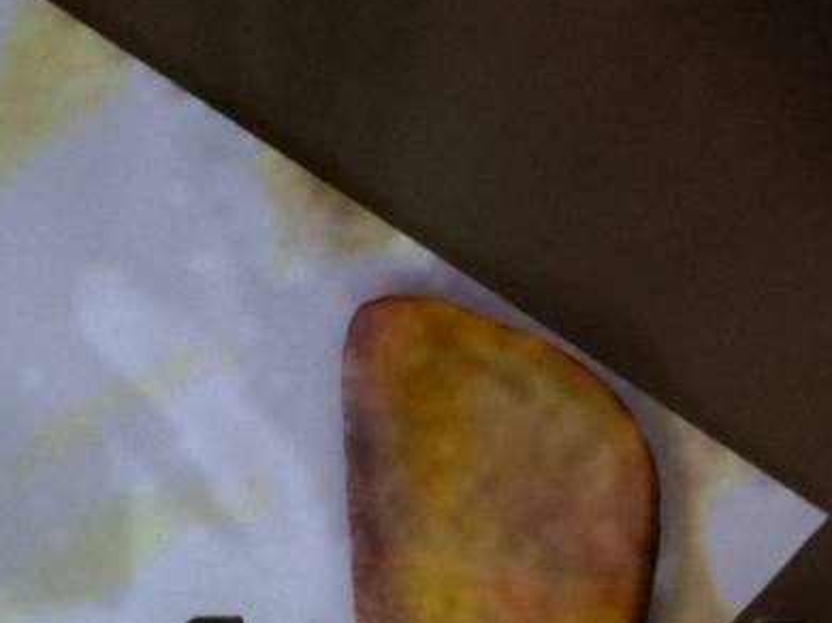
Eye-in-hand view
- required lateral move for the surface at (585, 203): right
- offset from gripper axis to the surface at (449, 357): 8 mm to the left and 44 mm up
- measured fingertip distance to the surface at (99, 310): 91 mm
- the surface at (585, 203) forward separation from fingertips along the gripper's pointing direction: 22 mm
